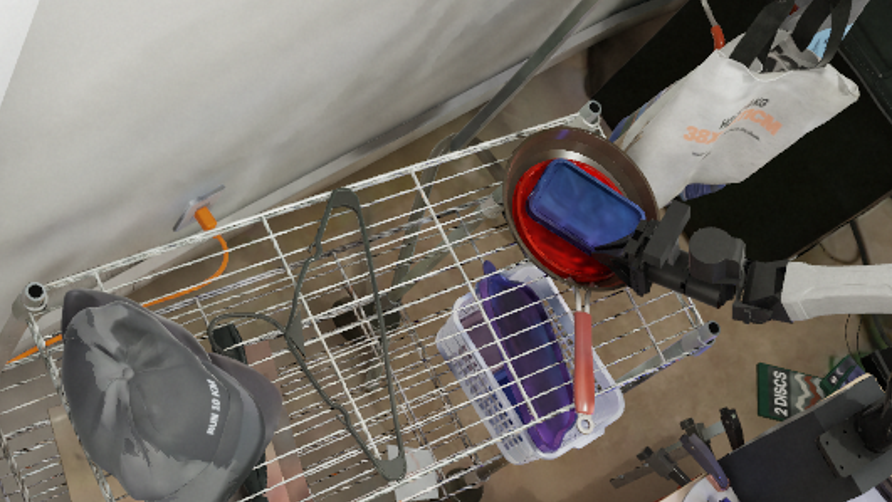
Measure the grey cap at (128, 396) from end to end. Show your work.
True span ~ 26.4 cm
Edges: (64, 347), (242, 483)
Apparent span = sqrt((242 - 64)**2 + (483 - 347)**2) = 224 px
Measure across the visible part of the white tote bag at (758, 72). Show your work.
True span ~ 18.4 cm
Edges: (729, 42), (814, 128)
Apparent span = sqrt((814 - 729)**2 + (128 - 42)**2) = 121 px
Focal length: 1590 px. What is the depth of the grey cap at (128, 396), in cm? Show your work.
Distance from the camera = focal length * true span / apparent span = 1590 * 26.4 / 224 = 187.4 cm
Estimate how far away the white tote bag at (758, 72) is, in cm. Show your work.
Distance from the camera = focal length * true span / apparent span = 1590 * 18.4 / 121 = 241.8 cm
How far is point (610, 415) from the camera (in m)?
2.441
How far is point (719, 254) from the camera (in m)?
2.058
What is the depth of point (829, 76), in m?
2.296
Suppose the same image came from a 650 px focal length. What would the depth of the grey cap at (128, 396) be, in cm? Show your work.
Distance from the camera = focal length * true span / apparent span = 650 * 26.4 / 224 = 76.6 cm
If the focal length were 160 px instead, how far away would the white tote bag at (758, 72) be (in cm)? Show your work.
Distance from the camera = focal length * true span / apparent span = 160 * 18.4 / 121 = 24.3 cm
